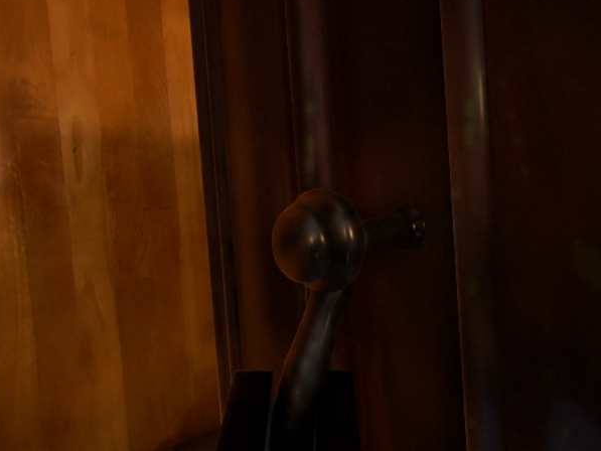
**Question:** What's the depth of the spot at pixel (467, 317) in this frame (mm)? Just the number.
**Answer:** 77

**Question:** Which sits in front relative to the camera, the spot at pixel (263, 74) or the spot at pixel (581, 17)?
**Answer:** spot at pixel (581, 17)

**Question:** i need the depth for the spot at pixel (345, 2)
In mm, please. Just the number.
**Answer:** 107

**Question:** I'd like to know the distance between the spot at pixel (486, 193) and the spot at pixel (395, 43). In mm, please. Just the number.
**Answer:** 42

